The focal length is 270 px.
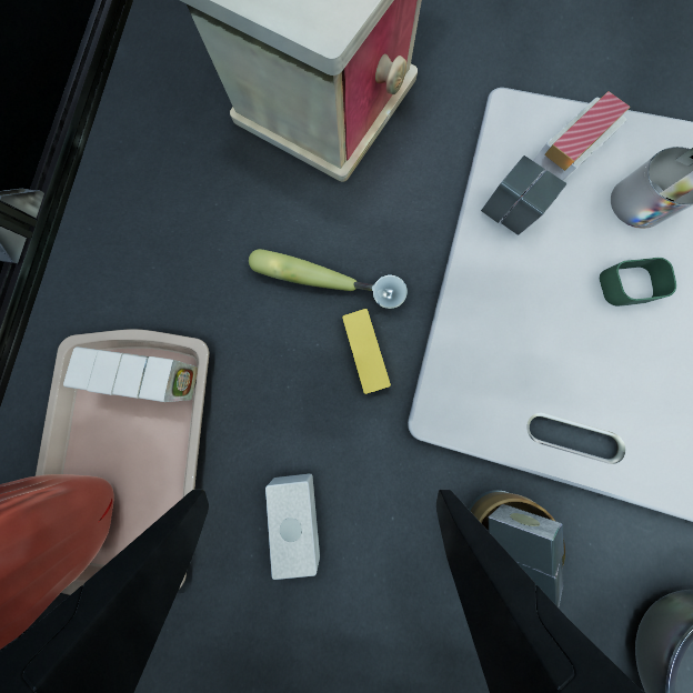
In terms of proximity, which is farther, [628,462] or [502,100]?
[502,100]

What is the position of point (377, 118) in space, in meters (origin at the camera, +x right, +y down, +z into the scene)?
(0.031, -0.236, 0.279)

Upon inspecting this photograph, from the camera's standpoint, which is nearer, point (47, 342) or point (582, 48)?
point (47, 342)

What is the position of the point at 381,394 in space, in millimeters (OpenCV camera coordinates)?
(32, 45, 251)

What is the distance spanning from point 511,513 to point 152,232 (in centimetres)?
41.8

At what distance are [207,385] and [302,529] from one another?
0.152 m

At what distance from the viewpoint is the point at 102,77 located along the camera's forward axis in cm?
30.5

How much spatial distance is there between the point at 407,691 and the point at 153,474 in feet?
0.910

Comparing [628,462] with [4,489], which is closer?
[4,489]

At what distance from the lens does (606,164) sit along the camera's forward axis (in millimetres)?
266

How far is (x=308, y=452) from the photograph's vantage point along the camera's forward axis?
24.7 cm

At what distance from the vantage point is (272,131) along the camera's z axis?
0.280 meters

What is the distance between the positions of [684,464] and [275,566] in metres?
0.347

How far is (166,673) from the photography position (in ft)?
0.746

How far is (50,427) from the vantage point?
9.66 inches

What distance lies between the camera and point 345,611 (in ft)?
0.750

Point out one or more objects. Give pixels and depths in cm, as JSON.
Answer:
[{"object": "dark green ring", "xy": [613, 285], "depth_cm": 23.8}, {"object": "speckled rectangular block", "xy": [295, 505], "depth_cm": 22.1}, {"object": "silver cylinder", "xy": [675, 176], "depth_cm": 24.7}]

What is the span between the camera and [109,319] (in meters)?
0.271
